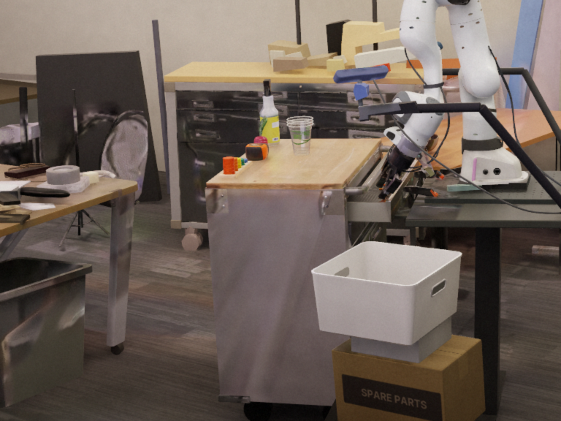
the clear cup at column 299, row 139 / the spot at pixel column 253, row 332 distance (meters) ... 0.7
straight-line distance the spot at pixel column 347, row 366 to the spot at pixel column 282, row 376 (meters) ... 1.2
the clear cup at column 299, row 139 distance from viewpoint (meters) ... 4.1
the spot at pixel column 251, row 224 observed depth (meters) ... 3.8
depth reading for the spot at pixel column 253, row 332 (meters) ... 3.9
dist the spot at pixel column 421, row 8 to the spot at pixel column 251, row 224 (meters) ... 0.9
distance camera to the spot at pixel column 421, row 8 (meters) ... 3.6
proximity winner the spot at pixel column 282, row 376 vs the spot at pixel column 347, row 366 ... spot at pixel column 347, row 366
